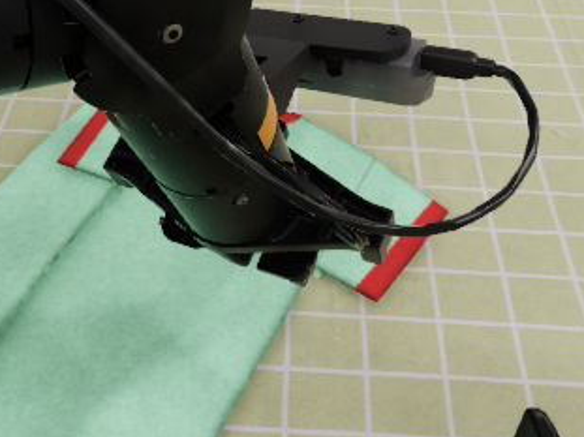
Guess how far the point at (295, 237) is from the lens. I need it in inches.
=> 12.4 in
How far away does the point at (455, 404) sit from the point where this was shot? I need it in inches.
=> 16.4 in
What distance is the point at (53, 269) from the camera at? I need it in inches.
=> 18.0 in
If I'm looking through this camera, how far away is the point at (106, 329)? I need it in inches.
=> 16.9 in
